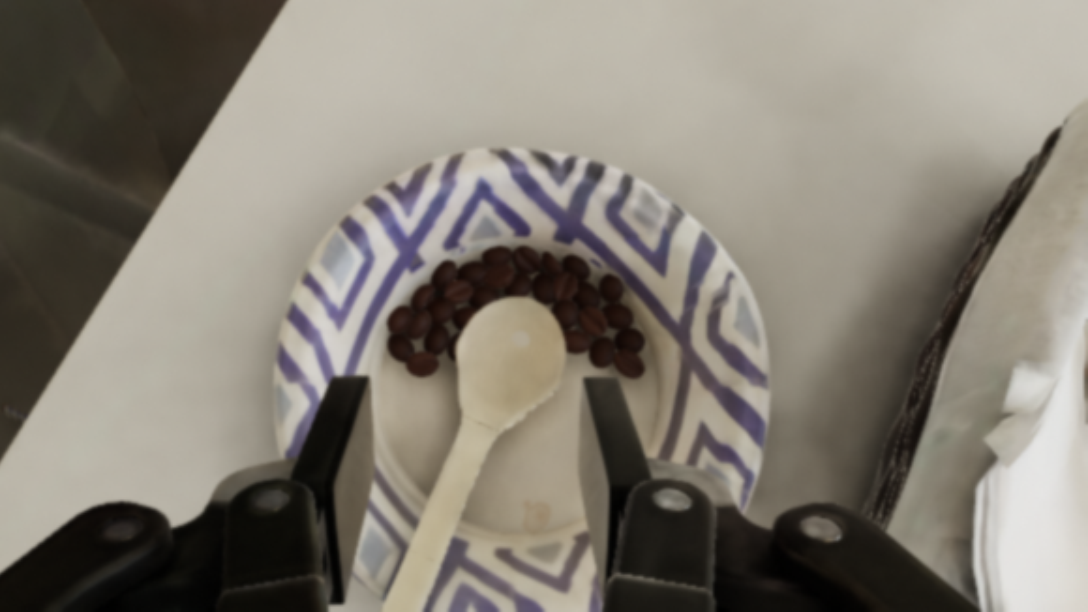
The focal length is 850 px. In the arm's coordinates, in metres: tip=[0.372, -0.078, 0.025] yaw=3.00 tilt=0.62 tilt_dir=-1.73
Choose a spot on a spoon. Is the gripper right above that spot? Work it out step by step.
Spoon: at (501, 382)
Going straight down, the gripper lands at: (477, 453)
Error right in the picture ≈ 0.008 m
Error up in the picture ≈ 0.025 m
Picture right, in the arm's axes = (cos(yaw), sin(yaw)) = (cos(3.00), sin(3.00)) = (-0.990, 0.141)
Picture up, in the arm's axes = (-sin(yaw), cos(yaw)) = (-0.141, -0.990)
Move = error right · picture right + error up · picture up = 0.008 · (-0.990, 0.141) + 0.025 · (-0.141, -0.990) = (-0.011, -0.024) m
Goal = tip + move = (0.372, -0.078) + (-0.011, -0.024) = (0.361, -0.102) m
Distance to move = √((-0.011)² + (-0.024)²) = 0.026 m
Lined up (within 0.02 m)? 0.026 ≥ 0.02, so no
